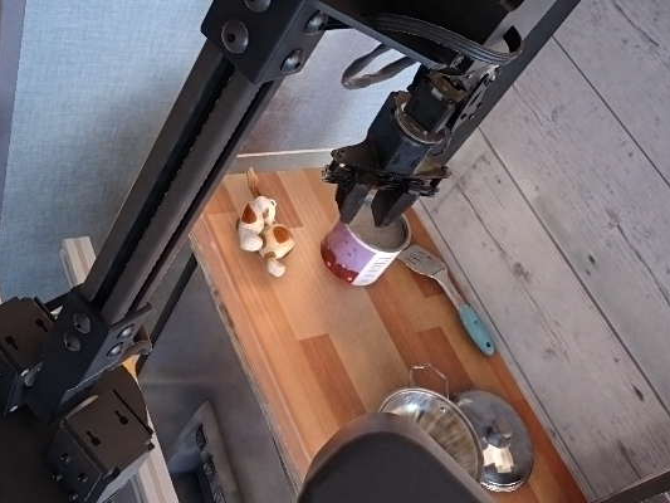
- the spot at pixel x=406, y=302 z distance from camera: 65.9cm
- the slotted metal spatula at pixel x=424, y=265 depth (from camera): 67.8cm
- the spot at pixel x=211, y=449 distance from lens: 61.1cm
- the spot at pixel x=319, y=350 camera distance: 58.6cm
